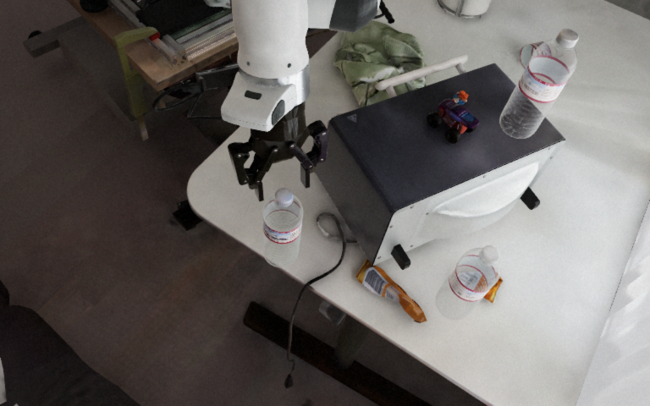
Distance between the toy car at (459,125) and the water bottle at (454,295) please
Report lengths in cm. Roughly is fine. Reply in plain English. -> Taking depth into account, the toy car at (459,125) and the water bottle at (454,295) are 27 cm apart.
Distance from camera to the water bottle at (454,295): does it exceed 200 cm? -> no
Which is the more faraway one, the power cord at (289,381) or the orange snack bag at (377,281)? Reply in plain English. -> Out of the power cord at (289,381) and the orange snack bag at (377,281), the one further from the camera is the power cord.
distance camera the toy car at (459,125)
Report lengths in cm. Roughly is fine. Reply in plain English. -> The toy car at (459,125) sits 87 cm from the camera.
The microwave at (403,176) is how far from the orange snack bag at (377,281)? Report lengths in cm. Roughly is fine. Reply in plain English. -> The orange snack bag at (377,281) and the microwave at (403,176) sit about 21 cm from each other.
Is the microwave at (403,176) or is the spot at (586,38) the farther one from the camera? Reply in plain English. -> Between the microwave at (403,176) and the spot at (586,38), the more distant from the lens is the spot at (586,38).
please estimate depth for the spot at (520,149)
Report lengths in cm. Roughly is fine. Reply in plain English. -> The spot at (520,149) sits 89 cm from the camera.
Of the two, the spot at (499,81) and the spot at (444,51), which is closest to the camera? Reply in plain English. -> In this photo, of the spot at (499,81) and the spot at (444,51), the one closer to the camera is the spot at (499,81).
